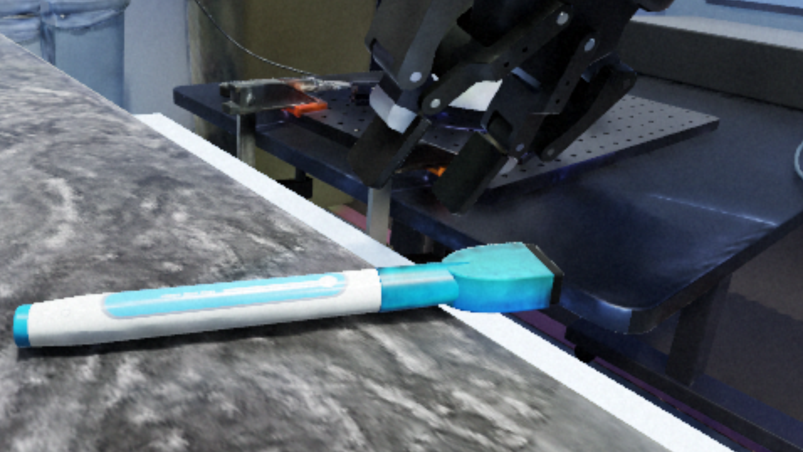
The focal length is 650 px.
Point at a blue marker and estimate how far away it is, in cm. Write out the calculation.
Position in the image: (190, 315)
Endpoints: (13, 327), (455, 279)
Size in the image = sqrt((455 - 13)**2 + (327 - 279)**2) = 445 px
Physical size ~ 9.1 cm
Distance from the camera = focal length * physical size / size in the image = 650 * 9.1 / 445 = 13.3 cm
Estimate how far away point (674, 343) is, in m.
1.44
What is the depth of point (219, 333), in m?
0.14
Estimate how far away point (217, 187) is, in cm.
22.5
